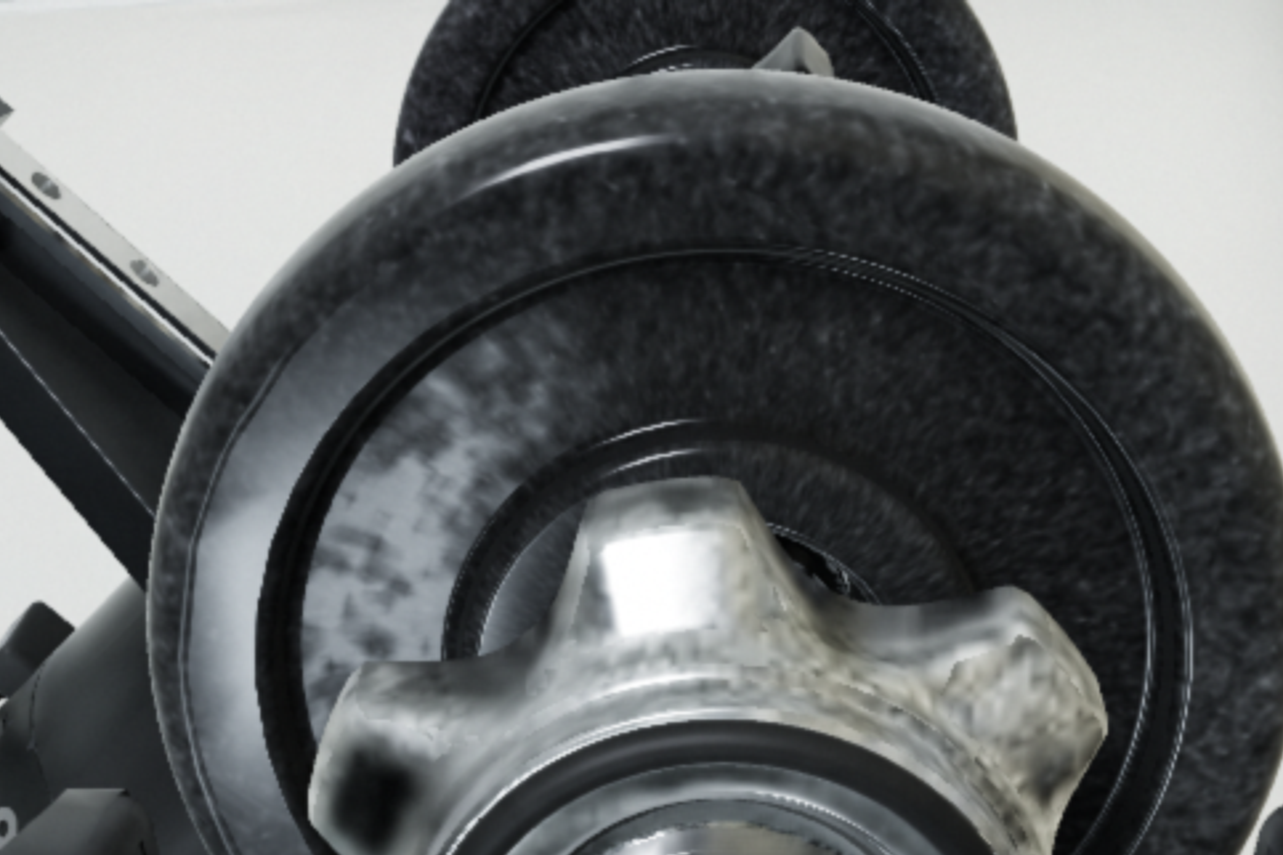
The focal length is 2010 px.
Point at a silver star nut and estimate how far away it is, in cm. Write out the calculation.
Pixel: (428, 752)
Edges: (329, 715), (1104, 715)
Apparent size = 1104 - 329 = 775 px
Real size ≈ 4.8 cm
Depth = focal length × real size / apparent size = 2010 × 4.8 / 775 = 12.4 cm
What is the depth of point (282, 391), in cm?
15.0
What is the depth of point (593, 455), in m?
0.153
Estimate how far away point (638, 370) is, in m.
0.151
